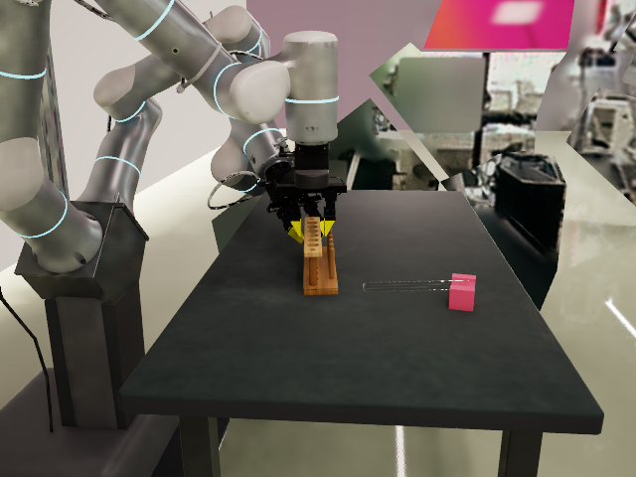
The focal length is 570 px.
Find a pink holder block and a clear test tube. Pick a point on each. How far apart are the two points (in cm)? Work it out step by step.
Pink holder block: at (463, 298), depth ≈ 100.5 cm
Clear test tube: at (393, 286), depth ≈ 106.6 cm
Gap across the image ≈ 11.7 cm
Depth gap = 106.6 - 100.5 = 6.1 cm
Total distance = √(gap across the image² + depth gap²) = √(11.7² + 6.1²) = 13.2 cm
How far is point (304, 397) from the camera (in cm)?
76.0
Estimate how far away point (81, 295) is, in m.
1.379
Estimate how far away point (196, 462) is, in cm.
86.6
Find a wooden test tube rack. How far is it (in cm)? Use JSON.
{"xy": [322, 262], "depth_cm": 120.3}
